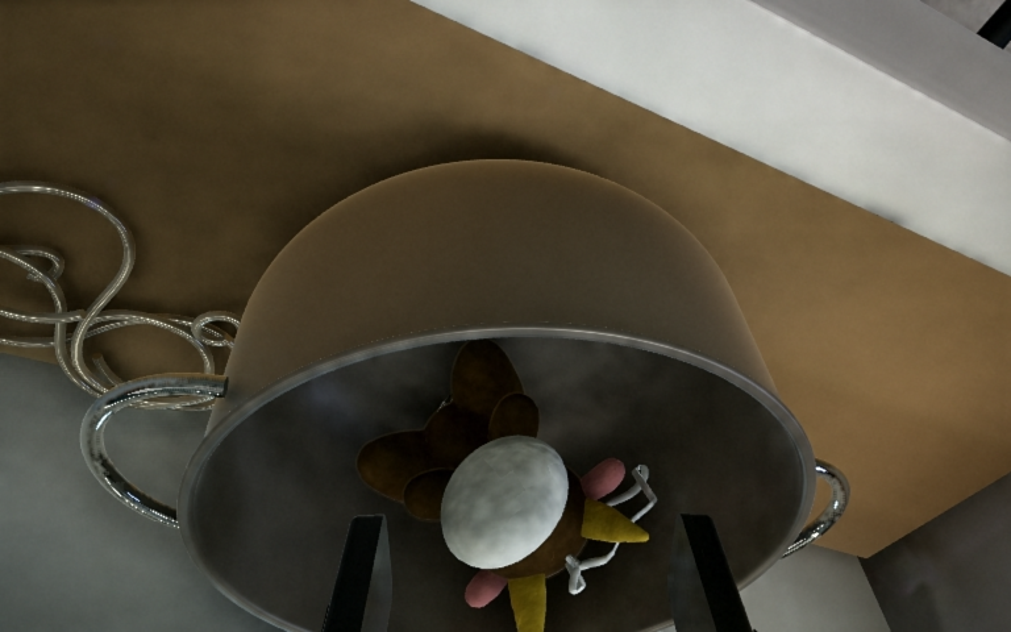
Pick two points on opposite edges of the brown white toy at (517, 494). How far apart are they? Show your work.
Real span: about 5.2 cm
Edge pixels: (434, 411), (590, 567)
Span in the image = sqrt((590 - 434)^2 + (567 - 411)^2) = 221 px
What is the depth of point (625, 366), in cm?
20.4
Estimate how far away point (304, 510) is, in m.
0.186
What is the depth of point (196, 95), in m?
0.147
